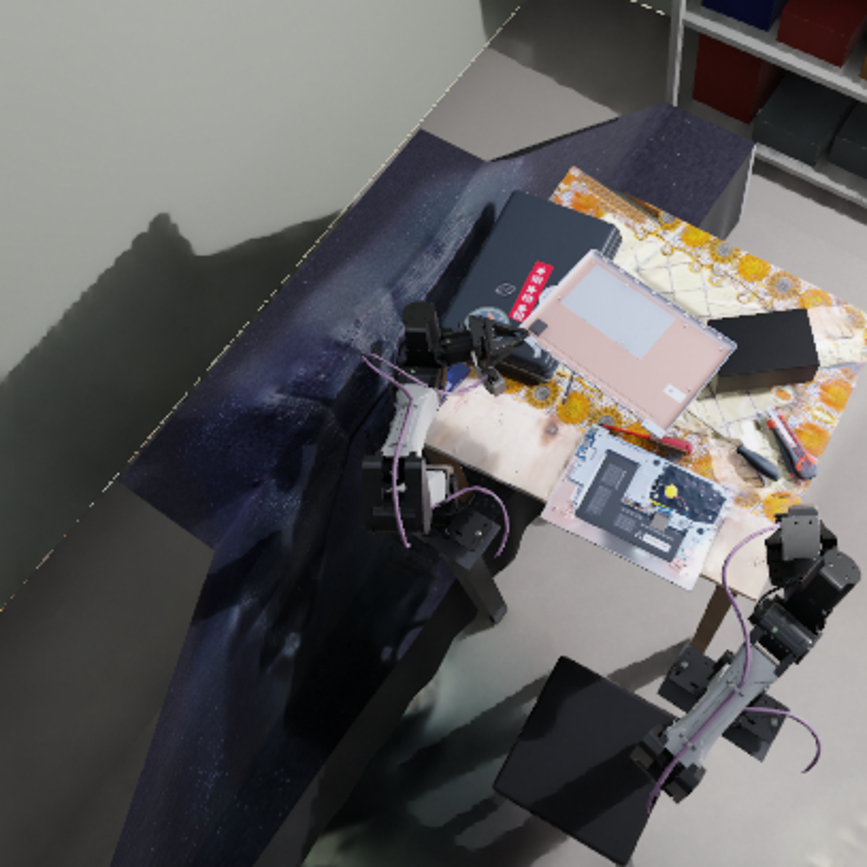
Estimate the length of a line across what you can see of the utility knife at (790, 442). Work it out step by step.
Real span ≈ 16.3 cm
Opposite edges: (771, 406), (811, 479)
Span in pixels = √((811 - 771)² + (479 - 406)²) = 83 px
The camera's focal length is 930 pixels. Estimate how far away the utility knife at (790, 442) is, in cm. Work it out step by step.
Depth = focal length · real span / span in pixels = 930 · 16.3 / 83 = 182.6 cm
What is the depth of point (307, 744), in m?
2.171
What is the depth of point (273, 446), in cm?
176.4
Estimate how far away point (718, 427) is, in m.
1.862
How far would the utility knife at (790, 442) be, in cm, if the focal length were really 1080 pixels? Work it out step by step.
Depth = focal length · real span / span in pixels = 1080 · 16.3 / 83 = 212.1 cm
